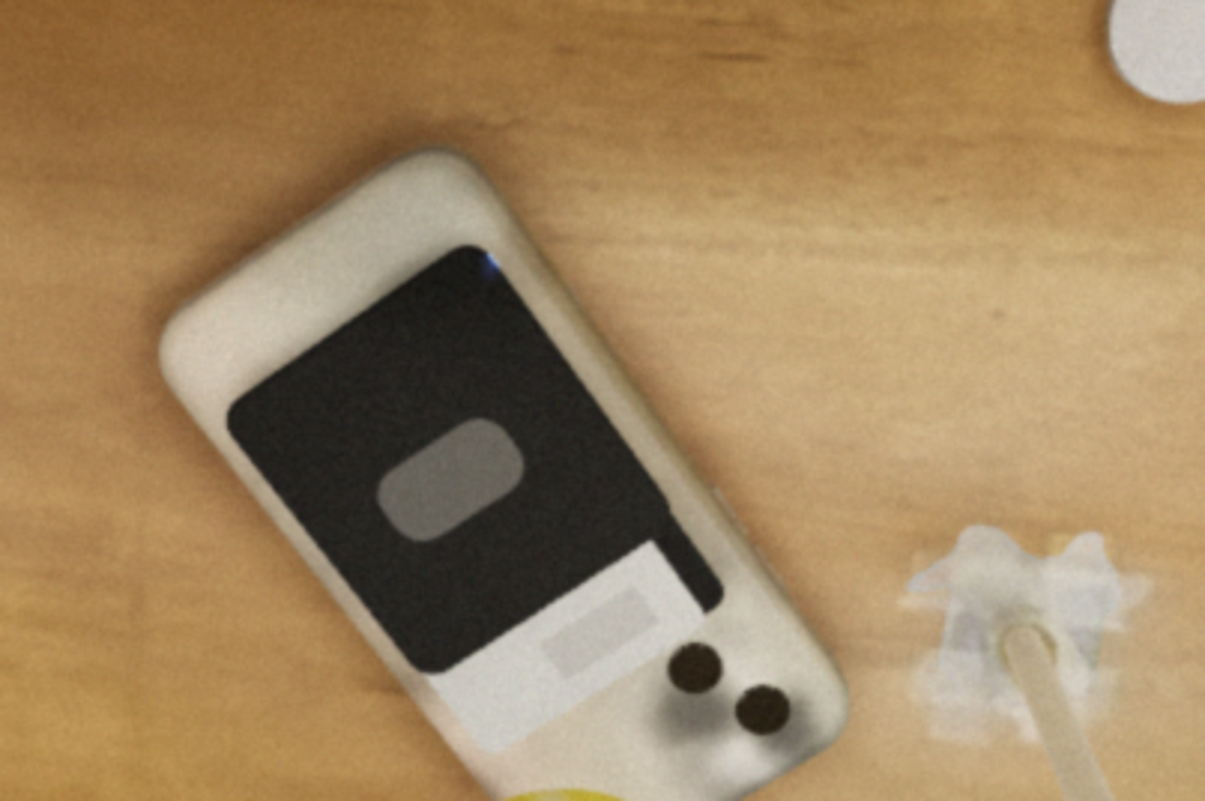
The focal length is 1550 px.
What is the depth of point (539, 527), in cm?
29.2
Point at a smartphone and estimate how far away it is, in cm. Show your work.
Position in the image: (476, 419)
Edge pixels: (359, 629), (661, 412)
Size in pixels = sqrt((661 - 359)^2 + (629 - 412)^2) = 372 px
Actual size ≈ 7.3 cm
Depth = focal length * actual size / size in pixels = 1550 * 7.3 / 372 = 30.4 cm
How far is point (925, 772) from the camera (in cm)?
32.0
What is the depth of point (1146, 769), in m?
0.319
